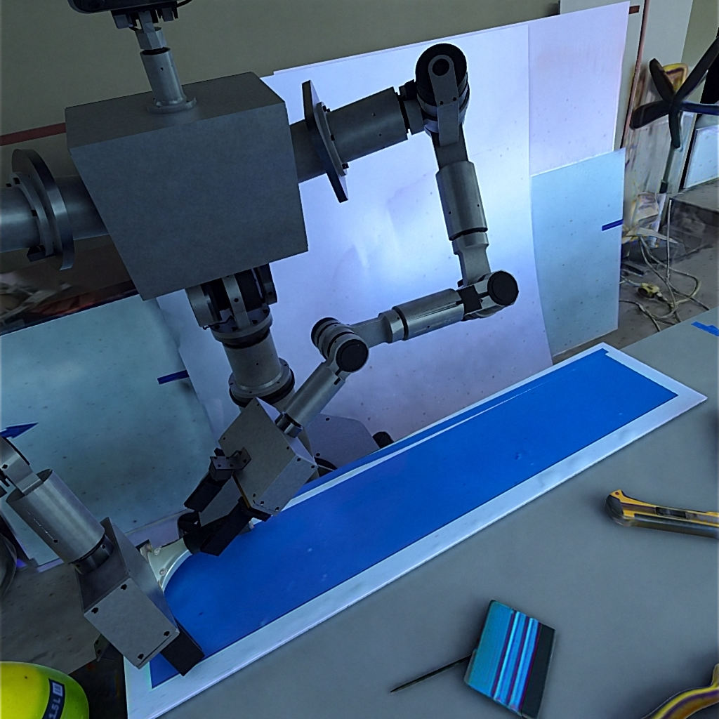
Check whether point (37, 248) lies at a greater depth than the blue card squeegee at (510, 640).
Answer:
yes
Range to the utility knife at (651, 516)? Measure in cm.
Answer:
approximately 59.6 cm
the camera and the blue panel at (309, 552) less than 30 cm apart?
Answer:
no
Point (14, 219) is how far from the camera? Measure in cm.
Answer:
approximately 63.1 cm
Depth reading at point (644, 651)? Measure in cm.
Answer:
approximately 49.6 cm
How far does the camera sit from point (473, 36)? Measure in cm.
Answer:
approximately 140.4 cm
